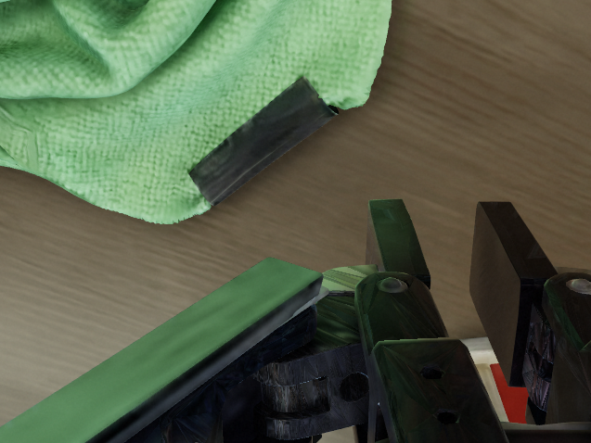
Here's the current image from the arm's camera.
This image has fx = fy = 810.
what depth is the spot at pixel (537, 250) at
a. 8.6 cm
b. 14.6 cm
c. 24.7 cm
b.
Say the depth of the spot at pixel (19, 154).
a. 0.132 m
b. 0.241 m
b.
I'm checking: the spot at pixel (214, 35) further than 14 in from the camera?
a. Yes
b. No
b.
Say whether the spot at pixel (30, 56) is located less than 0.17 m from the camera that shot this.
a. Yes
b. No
b.
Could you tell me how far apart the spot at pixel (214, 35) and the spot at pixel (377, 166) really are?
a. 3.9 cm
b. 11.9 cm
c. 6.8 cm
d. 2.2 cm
c.
